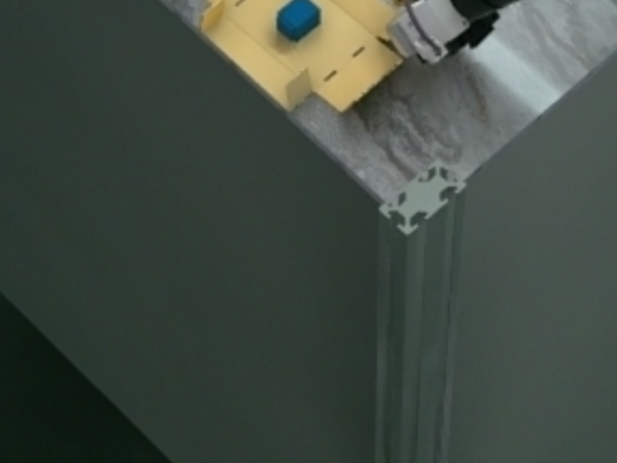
- viewer distance to the small blue block located at x=298, y=22: 3.07 m
- more distant: the surface at x=380, y=69 or the surface at x=468, y=429: the surface at x=380, y=69
- Distance (the small blue block located at x=298, y=22, the surface at x=536, y=378): 0.77 m
- line length the surface at x=502, y=461 to the surface at x=266, y=251: 0.43 m
- depth to the surface at x=324, y=251: 2.11 m
- the surface at x=536, y=378 depth from viewpoint: 2.43 m
- measured depth of the surface at x=266, y=251: 2.22 m
